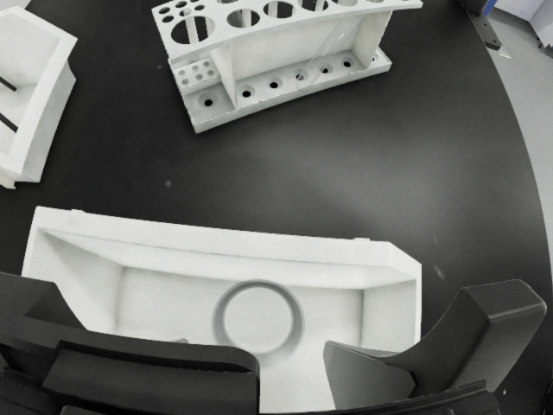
### How far is the white test tube rack at pixel 257,51 from the small beaker at pixel 251,308?
21.2 centimetres

### How far is the glass tube at pixel 308,78 from the spot at pixel 406,193?
13.3 centimetres

### How far is the spot at pixel 73,53 from the spot at pixel 232,231?
34.5 centimetres

